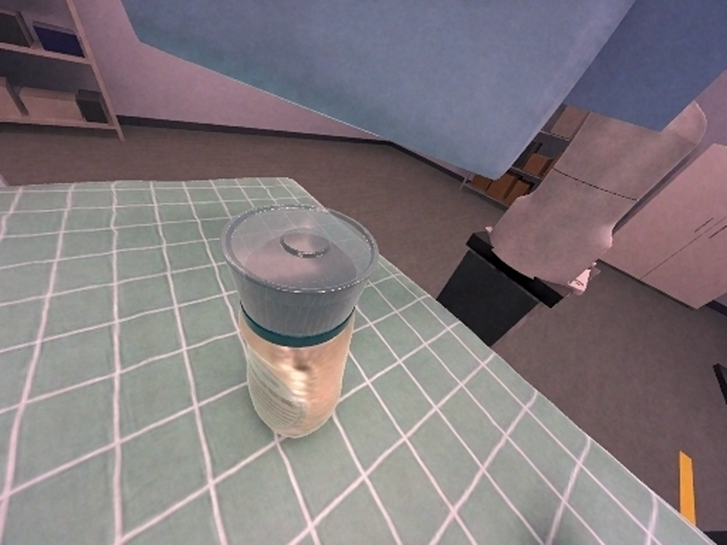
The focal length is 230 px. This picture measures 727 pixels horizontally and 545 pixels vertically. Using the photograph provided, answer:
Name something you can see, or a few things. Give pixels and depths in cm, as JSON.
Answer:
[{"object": "beige sauce bottle", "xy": [274, 388], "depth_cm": 11.6}]

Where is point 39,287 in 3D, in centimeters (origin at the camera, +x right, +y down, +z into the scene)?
(-26.8, 1.2, 19.0)

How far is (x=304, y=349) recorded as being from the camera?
0.088m

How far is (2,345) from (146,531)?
16.3 cm

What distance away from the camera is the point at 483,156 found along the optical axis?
7.9 centimetres

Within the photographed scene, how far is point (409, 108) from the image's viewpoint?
0.079 meters

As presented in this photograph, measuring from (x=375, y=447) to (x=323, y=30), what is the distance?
224 millimetres

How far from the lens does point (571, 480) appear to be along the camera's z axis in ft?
0.587

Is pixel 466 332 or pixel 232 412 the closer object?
pixel 232 412

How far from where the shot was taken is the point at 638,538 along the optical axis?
16.1 centimetres

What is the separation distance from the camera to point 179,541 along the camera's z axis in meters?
0.115

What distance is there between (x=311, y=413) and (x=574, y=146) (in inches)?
17.29

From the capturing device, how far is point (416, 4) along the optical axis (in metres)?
0.063

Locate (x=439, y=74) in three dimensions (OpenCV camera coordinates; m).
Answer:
(0.023, -0.060, 0.070)

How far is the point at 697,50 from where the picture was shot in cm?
8.3

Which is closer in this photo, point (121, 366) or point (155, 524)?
point (155, 524)

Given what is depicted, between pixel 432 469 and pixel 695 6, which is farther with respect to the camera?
pixel 432 469

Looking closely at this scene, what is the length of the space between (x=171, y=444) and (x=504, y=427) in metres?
0.246
